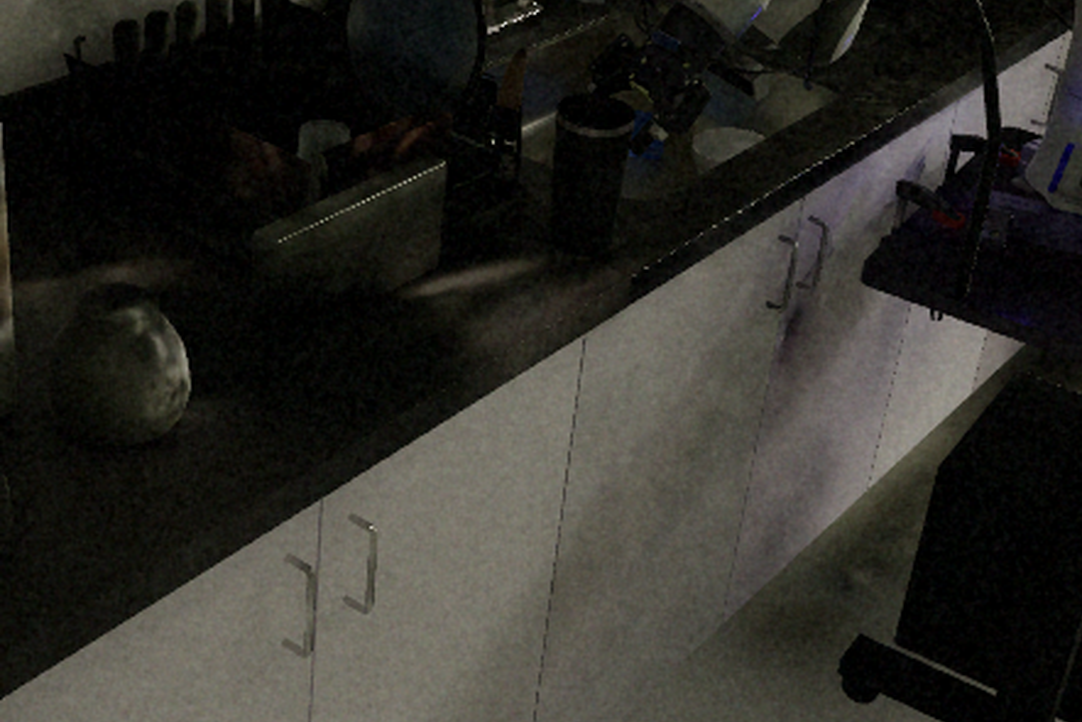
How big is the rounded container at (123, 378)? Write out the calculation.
Actual size: about 14.3 cm
Opposite edges: (117, 281), (117, 445)
Size in pixels = 445 - 281 = 164 px
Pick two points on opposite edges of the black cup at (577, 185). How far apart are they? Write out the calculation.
Actual size: about 7.5 cm
Opposite edges: (553, 183), (621, 190)
Size in pixels = sqrt((621 - 553)^2 + (190 - 183)^2) = 68 px
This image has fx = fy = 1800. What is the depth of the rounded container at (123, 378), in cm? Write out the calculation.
Distance from the camera = focal length * actual size / size in pixels = 1800 * 14.3 / 164 = 157.0 cm
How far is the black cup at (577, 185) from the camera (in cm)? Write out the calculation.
Distance from the camera = focal length * actual size / size in pixels = 1800 * 7.5 / 68 = 198.5 cm
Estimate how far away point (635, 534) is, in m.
2.278
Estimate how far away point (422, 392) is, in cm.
172.7
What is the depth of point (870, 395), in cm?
285.0
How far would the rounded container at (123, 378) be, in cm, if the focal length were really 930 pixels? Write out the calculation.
Distance from the camera = focal length * actual size / size in pixels = 930 * 14.3 / 164 = 81.1 cm
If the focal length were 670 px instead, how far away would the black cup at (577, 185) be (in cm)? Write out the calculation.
Distance from the camera = focal length * actual size / size in pixels = 670 * 7.5 / 68 = 73.9 cm
